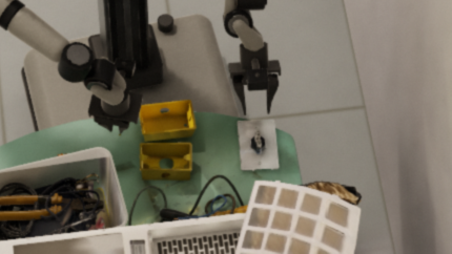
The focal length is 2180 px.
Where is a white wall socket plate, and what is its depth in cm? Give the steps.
Pixel: (257, 142)
Edges: (239, 146), (276, 143)
Apparent size = sqrt((276 - 239)^2 + (146 - 143)^2) = 37 px
Actual size: about 7.6 cm
Distance = focal length * actual size / apparent size = 2180 * 7.6 / 37 = 447.8 cm
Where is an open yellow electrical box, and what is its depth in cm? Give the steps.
Pixel: (177, 173)
Edges: (140, 161), (192, 161)
Apparent size = 192 - 140 = 52 px
Actual size: about 10.9 cm
Distance = focal length * actual size / apparent size = 2180 * 10.9 / 52 = 457.0 cm
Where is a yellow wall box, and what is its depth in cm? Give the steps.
Pixel: (171, 128)
Edges: (140, 123), (194, 117)
Apparent size = sqrt((194 - 140)^2 + (123 - 117)^2) = 54 px
Actual size: about 11.7 cm
Distance = focal length * actual size / apparent size = 2180 * 11.7 / 54 = 472.3 cm
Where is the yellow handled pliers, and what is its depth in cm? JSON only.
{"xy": [13, 216], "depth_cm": 426.0}
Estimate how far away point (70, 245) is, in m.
4.116
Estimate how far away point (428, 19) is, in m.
4.383
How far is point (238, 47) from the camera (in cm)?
553.7
